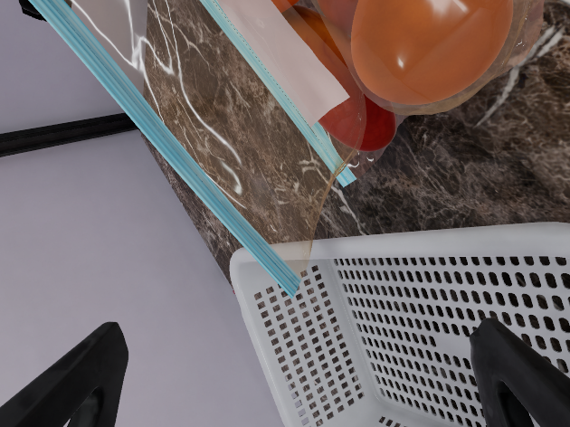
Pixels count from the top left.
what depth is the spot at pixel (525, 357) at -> 8.0 cm
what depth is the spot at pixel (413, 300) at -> 34.2 cm
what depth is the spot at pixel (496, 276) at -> 27.7 cm
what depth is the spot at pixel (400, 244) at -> 19.7 cm
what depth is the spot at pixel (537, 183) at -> 23.2 cm
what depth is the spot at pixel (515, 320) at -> 26.9 cm
